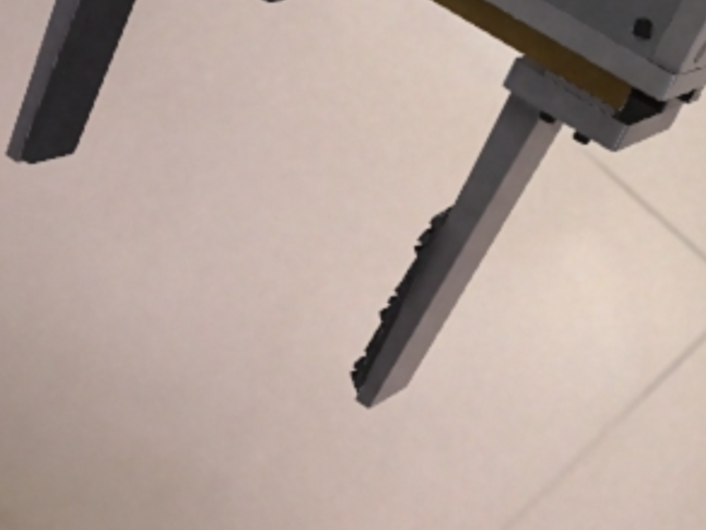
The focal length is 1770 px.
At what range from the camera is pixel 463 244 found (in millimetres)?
374

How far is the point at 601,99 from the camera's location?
0.346m

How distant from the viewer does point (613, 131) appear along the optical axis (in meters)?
0.345

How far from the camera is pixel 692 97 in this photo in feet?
1.195

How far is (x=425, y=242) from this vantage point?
37.9cm

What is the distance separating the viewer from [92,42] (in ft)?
1.365

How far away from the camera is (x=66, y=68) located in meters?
0.413

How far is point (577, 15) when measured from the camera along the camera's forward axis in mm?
340

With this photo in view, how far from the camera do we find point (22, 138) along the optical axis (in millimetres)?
422
